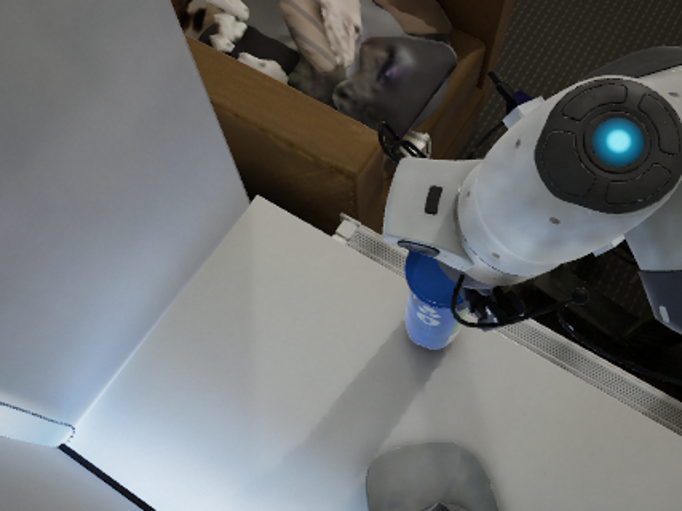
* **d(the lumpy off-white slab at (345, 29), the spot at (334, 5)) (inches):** 2
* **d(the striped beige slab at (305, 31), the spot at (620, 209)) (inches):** 41
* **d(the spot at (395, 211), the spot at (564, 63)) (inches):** 70
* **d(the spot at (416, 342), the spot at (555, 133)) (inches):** 21
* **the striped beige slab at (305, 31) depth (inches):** 48
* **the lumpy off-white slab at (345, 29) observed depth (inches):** 50
